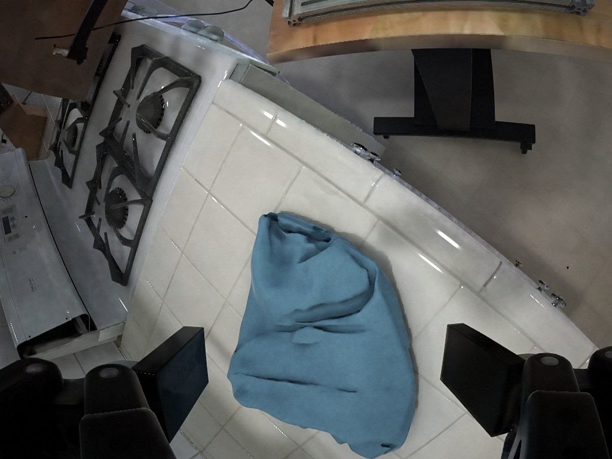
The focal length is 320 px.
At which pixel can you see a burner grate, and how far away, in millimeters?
[190,83], 445 millimeters

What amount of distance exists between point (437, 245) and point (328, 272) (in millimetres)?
116

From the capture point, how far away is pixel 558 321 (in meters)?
0.24

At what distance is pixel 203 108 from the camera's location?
1.454 ft

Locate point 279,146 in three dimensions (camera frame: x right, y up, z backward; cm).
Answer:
(-3.3, 10.4, -38.4)

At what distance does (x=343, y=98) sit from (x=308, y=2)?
2.914 feet

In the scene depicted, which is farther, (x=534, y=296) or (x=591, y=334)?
(x=591, y=334)

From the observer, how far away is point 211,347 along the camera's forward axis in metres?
0.46

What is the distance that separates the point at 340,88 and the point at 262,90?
0.91m

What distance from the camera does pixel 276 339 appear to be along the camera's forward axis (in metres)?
0.32

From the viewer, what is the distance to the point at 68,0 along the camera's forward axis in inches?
16.26

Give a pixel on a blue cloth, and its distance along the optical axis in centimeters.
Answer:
(299, 347), 30.8 centimeters

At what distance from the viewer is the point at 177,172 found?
47.9 cm

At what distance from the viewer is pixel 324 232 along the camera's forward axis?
0.33 m

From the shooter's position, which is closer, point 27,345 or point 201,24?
point 27,345

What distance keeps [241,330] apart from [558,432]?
1.200ft

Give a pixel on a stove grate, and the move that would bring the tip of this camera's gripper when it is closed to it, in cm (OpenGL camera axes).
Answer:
(65, 178), offset (-70.3, 18.8, -61.3)

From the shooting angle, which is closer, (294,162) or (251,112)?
(294,162)

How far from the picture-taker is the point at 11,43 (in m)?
0.37

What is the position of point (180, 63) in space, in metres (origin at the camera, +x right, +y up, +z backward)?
(-0.221, 0.293, -0.473)
